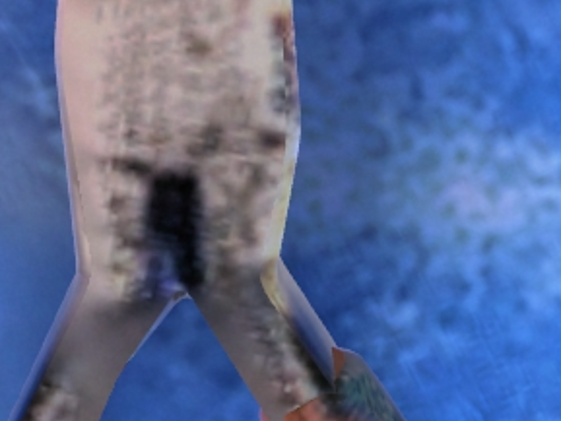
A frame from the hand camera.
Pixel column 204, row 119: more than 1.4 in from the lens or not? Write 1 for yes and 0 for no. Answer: 1
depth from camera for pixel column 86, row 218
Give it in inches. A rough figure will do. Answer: 3 in
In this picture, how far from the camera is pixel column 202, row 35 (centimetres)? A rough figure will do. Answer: 8 cm
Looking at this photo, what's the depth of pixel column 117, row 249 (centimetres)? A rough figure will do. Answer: 9 cm
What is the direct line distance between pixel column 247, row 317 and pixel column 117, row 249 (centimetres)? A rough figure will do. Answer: 1 cm
